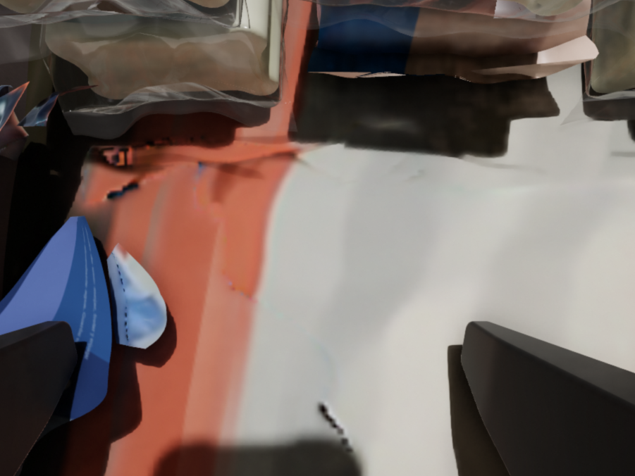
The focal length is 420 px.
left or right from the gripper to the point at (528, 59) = right
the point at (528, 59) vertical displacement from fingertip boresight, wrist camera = up 60mm
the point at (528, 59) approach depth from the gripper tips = 33mm
